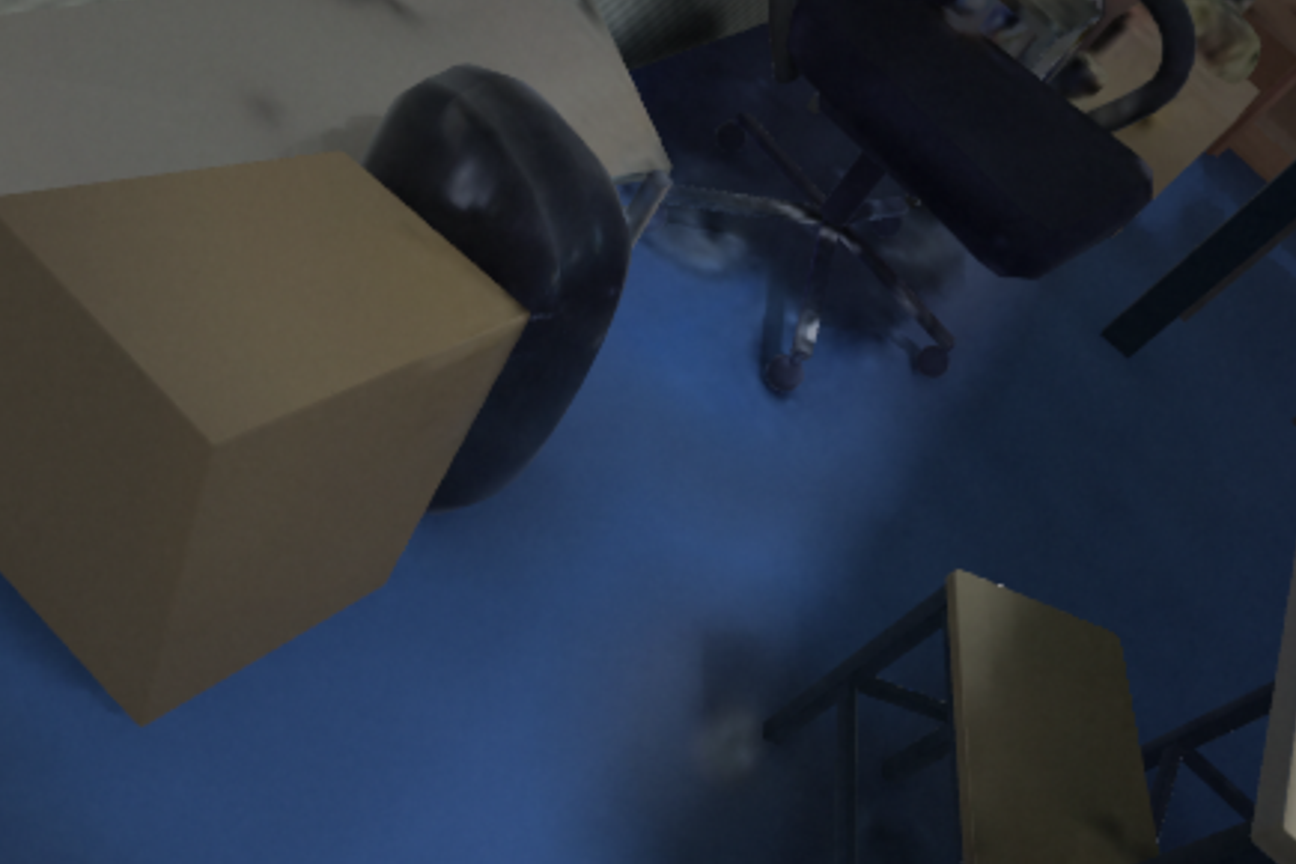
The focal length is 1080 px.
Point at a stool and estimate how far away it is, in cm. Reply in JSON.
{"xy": [1014, 773], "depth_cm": 98.5}
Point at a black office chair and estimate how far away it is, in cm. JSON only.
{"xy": [999, 192], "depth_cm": 152.4}
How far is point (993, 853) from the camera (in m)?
0.922
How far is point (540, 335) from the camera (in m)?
1.051
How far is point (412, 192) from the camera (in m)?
0.902
